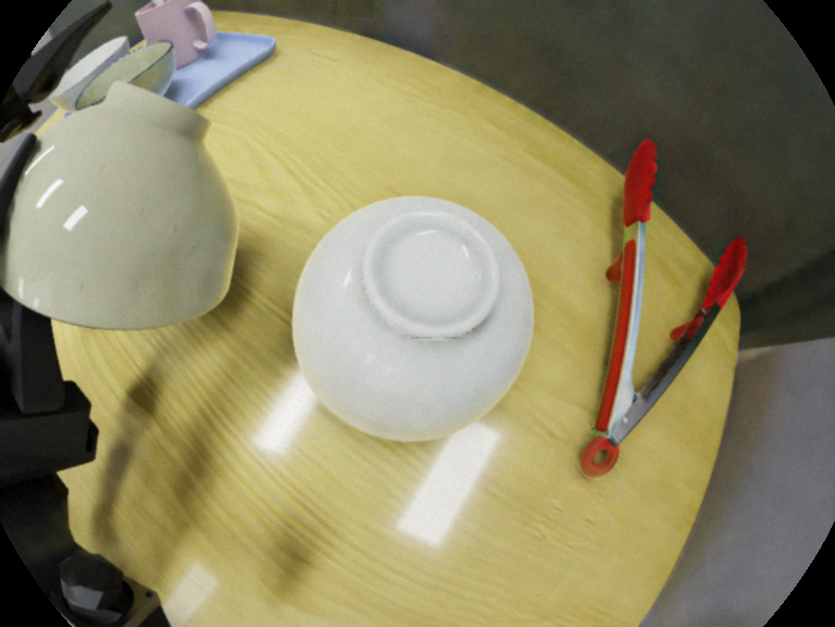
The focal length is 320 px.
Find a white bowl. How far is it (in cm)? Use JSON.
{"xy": [365, 323], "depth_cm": 11.3}
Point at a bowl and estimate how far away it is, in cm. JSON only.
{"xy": [116, 196], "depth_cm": 5.3}
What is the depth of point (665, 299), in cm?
20.6
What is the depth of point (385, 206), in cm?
13.5
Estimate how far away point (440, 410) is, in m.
0.120
